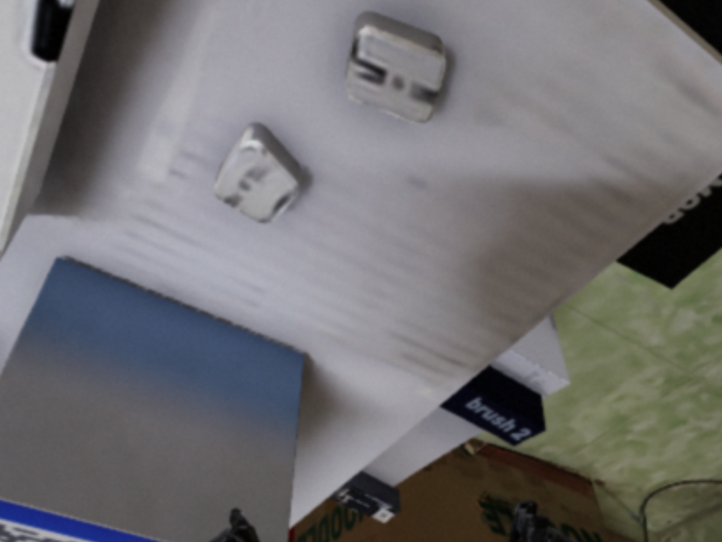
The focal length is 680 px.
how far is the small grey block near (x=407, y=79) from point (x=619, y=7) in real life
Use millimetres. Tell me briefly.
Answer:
It's about 46 mm.
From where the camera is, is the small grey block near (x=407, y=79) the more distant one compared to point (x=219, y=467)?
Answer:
No.
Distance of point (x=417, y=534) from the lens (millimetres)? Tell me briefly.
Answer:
Looks like 996 mm.
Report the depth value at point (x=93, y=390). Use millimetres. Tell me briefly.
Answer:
Maybe 167 mm.
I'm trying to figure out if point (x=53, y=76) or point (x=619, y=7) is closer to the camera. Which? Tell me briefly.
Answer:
Point (x=53, y=76), by the look of it.
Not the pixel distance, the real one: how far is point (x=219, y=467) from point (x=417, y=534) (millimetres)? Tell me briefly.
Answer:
About 901 mm, straight-line.
